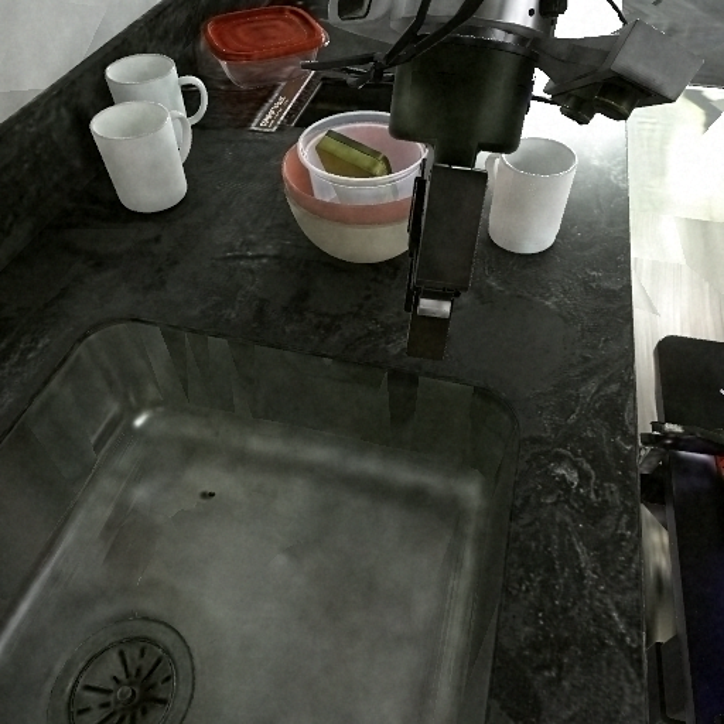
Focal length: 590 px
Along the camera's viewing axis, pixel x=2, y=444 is forty-six centimetres out.
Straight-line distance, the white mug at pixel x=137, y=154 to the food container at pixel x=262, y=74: thirty centimetres.
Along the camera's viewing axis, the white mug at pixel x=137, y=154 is fifty-nine centimetres out.
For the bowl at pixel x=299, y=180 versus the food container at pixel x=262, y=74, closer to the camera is the bowl.
